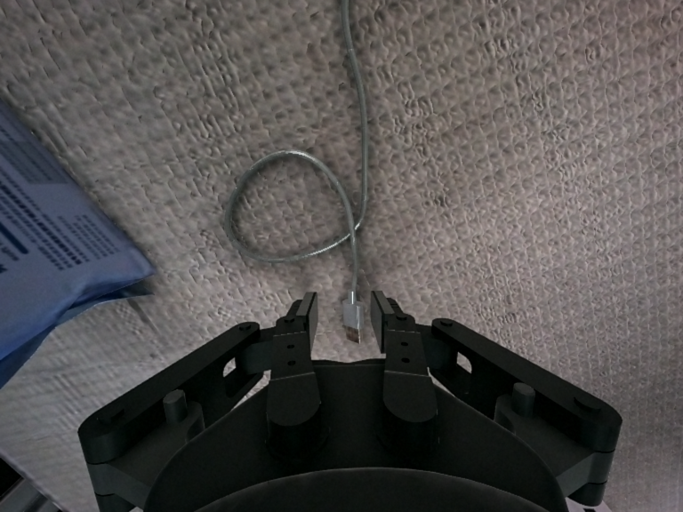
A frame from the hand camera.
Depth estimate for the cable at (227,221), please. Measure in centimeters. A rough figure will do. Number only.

15

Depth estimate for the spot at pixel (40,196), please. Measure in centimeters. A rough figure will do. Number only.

12

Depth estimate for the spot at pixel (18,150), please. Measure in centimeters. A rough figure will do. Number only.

13

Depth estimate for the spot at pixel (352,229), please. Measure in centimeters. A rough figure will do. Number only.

15

